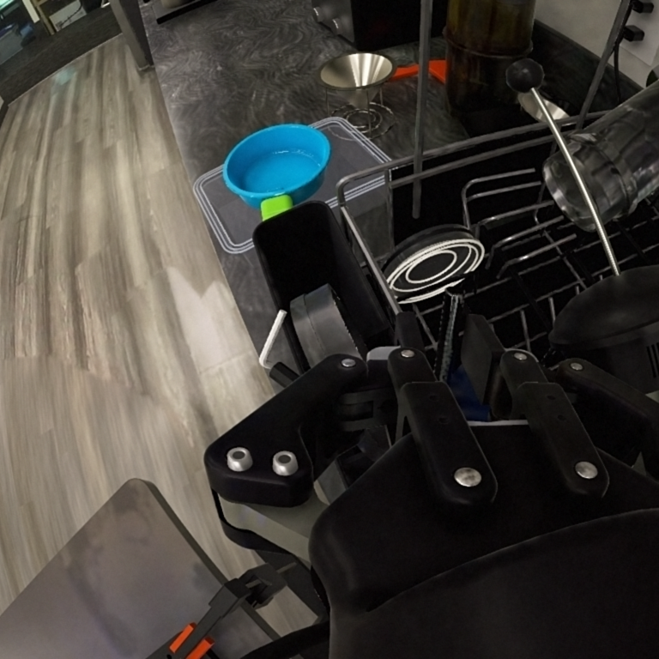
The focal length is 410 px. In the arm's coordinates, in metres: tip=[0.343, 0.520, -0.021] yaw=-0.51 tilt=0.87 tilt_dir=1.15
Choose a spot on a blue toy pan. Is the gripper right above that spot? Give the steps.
Blue toy pan: at (275, 177)
Spot straight below the gripper: (427, 380)
Gap right in the image ≈ -0.149 m
Gap up in the image ≈ 0.268 m
Image right, in the arm's axes = (cos(yaw), sin(yaw)) = (cos(-0.51), sin(-0.51)) = (0.873, -0.488)
Image up, in the arm's axes = (-sin(yaw), cos(yaw)) = (0.488, 0.873)
Move = gap right · image right + gap up · image up = -0.149 · (0.873, -0.488) + 0.268 · (0.488, 0.873) = (0.001, 0.307) m
New position = tip + move = (0.343, 0.520) + (0.001, 0.307) = (0.344, 0.827) m
Distance to move = √(0.001² + 0.307²) = 0.307 m
Lined up (within 0.02 m)? 0.307 ≥ 0.02, so no
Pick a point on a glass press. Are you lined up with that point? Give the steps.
Glass press: at (656, 121)
Spot straight below the gripper: (427, 380)
Gap right in the image ≈ 0.185 m
Gap up in the image ≈ 0.169 m
Image right, in the arm's axes = (cos(yaw), sin(yaw)) = (cos(-0.51), sin(-0.51)) = (0.873, -0.488)
Image up, in the arm's axes = (-sin(yaw), cos(yaw)) = (0.488, 0.873)
Move = gap right · image right + gap up · image up = 0.185 · (0.873, -0.488) + 0.169 · (0.488, 0.873) = (0.244, 0.057) m
New position = tip + move = (0.343, 0.520) + (0.244, 0.057) = (0.587, 0.577) m
Distance to move = √(0.244² + 0.057²) = 0.251 m
Lined up (within 0.02 m)? 0.251 ≥ 0.02, so no
